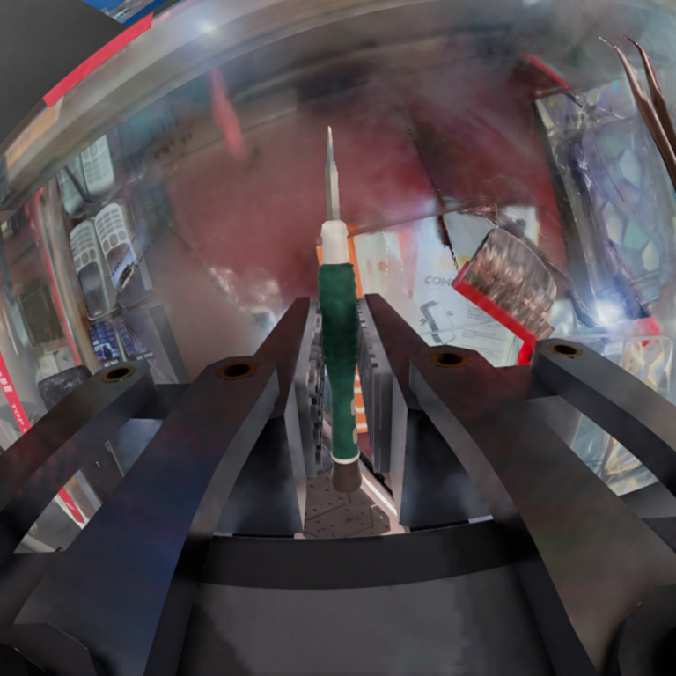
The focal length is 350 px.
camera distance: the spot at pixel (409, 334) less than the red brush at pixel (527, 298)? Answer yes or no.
yes

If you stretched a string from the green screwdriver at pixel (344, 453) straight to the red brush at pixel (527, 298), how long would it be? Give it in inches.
About 3.3in apart.

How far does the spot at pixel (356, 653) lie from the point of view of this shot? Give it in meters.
That's 0.016m.

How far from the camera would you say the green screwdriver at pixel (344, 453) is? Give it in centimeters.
It's about 11.5cm away.

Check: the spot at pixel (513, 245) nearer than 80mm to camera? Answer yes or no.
no

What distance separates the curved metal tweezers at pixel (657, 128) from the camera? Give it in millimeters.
Close to 81mm.

